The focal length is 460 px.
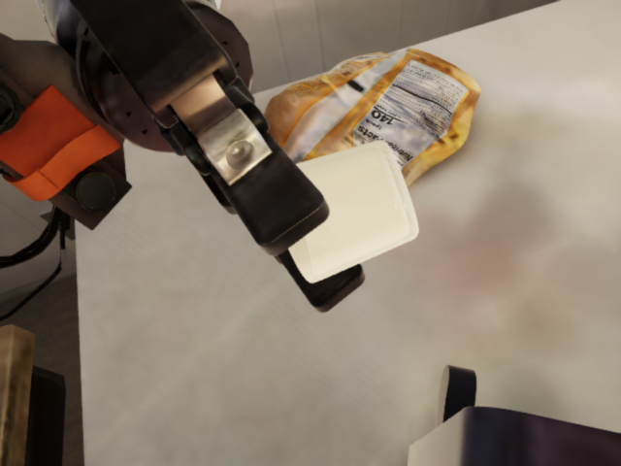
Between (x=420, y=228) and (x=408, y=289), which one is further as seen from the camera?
(x=420, y=228)

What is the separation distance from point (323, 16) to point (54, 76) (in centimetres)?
70.4

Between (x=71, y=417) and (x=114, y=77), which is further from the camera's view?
(x=71, y=417)

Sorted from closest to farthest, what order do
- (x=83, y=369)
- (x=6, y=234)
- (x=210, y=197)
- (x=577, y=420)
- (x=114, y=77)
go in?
(x=114, y=77) < (x=577, y=420) < (x=83, y=369) < (x=210, y=197) < (x=6, y=234)

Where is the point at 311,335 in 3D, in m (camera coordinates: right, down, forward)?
(0.001, 0.070, 0.310)

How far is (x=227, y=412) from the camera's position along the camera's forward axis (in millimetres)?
294

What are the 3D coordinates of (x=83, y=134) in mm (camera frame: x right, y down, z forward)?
(-120, -52, 242)

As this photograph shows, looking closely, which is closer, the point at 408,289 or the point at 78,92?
the point at 78,92

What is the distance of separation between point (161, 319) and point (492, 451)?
0.281 m

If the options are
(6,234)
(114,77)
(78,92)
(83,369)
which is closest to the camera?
(114,77)

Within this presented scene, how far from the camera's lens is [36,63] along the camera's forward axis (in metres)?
0.216

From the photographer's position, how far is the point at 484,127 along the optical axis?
37.2 cm

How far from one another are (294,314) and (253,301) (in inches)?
1.24

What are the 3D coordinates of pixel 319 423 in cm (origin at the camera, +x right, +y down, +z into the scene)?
(0.6, 11.9, 28.4)

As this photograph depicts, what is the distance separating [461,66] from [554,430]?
38.0cm

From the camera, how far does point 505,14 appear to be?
38.53 inches

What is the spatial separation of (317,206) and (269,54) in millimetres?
814

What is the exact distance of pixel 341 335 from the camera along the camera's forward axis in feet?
1.010

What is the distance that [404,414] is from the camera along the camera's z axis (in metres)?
0.281

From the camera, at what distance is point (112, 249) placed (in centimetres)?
36.1

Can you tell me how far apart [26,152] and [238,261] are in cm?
15.8

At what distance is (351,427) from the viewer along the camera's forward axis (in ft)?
0.921

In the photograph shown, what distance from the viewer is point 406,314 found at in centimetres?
30.9
